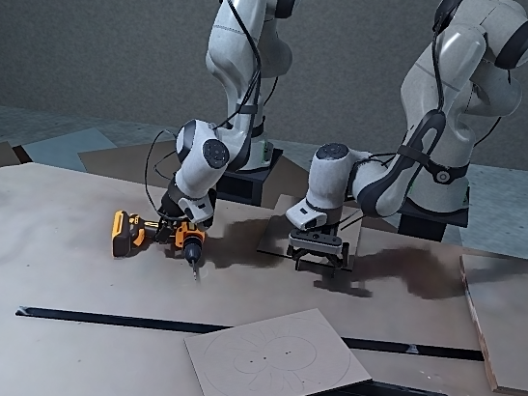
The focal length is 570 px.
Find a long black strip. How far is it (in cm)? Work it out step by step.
Position in the image: (101, 318)
Endpoints: (17, 310), (218, 330)
Span in pixels = √((218 − 17)² + (330 − 310)²) = 202 px
Actual span ≈ 46.9 cm
Depth = focal length × actual span / span in pixels = 570 × 46.9 / 202 = 132.3 cm
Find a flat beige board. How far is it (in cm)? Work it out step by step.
Position in the image: (303, 363)
Endpoints: (198, 380), (344, 342)
Span in pixels = √((344 − 198)² + (380 − 342)²) = 151 px
Actual span ≈ 31.8 cm
Depth = focal length × actual span / span in pixels = 570 × 31.8 / 151 = 120.0 cm
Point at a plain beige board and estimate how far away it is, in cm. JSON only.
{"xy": [527, 345], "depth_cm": 124.2}
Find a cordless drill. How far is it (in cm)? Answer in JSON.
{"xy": [128, 237], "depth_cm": 146.8}
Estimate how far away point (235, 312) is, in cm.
133.6
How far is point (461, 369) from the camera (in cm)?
120.9
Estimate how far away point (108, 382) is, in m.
1.160
